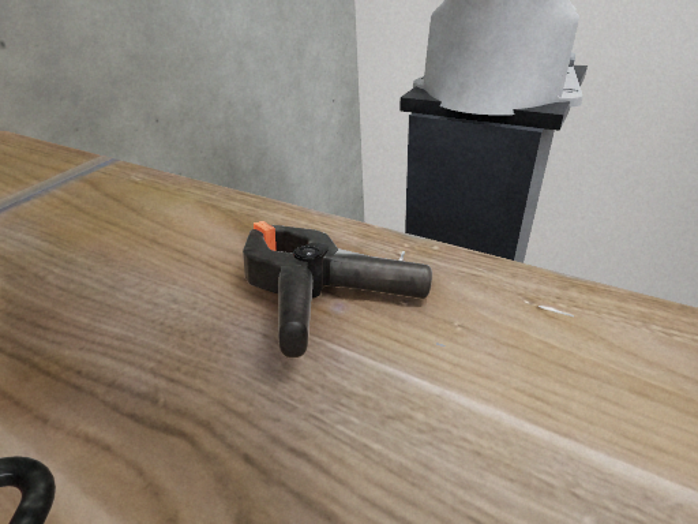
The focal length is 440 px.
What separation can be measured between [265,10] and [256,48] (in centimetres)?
7.1

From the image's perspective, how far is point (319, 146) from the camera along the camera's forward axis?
1.10m

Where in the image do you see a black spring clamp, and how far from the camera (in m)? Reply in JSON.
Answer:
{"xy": [278, 266], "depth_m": 0.223}

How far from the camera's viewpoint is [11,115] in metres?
0.53

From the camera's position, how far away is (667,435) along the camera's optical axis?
169 mm

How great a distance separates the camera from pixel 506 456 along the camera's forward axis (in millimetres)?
166

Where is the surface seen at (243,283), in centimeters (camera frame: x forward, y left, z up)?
(25.8, 6.2, -1.2)

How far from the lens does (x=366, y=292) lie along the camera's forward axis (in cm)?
24.6

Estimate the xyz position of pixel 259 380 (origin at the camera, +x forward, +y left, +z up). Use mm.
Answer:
(201, 41, -54)

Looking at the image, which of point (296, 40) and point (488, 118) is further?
point (296, 40)

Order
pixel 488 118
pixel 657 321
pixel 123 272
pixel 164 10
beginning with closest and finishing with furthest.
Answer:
pixel 657 321
pixel 123 272
pixel 488 118
pixel 164 10

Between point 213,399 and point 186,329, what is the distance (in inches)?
2.00

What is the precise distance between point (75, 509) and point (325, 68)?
1.04 m

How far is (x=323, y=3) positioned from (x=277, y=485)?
3.419 ft

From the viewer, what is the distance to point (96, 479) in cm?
16.7

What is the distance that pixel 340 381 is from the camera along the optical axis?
0.649ft

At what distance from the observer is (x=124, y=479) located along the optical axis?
6.54 inches

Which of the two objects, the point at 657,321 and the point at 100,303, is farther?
the point at 100,303
